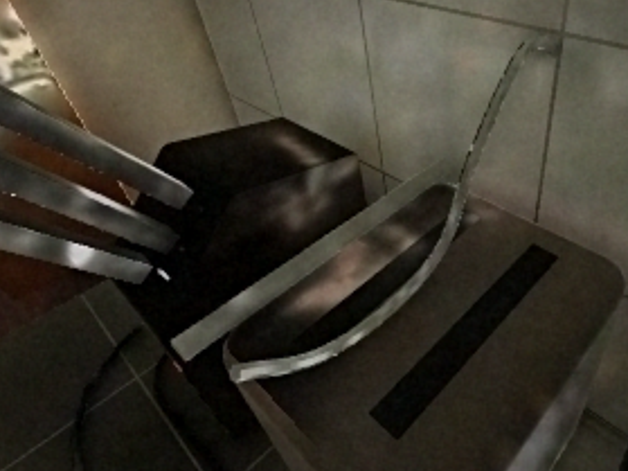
- The toaster cord at (275, 363) — depth, in cm? Digits only.
= 17.1
- Point (203, 39) — depth, in cm? Digits only.
= 57.3
- Point (554, 242) — depth, in cm? Digits only.
= 23.0
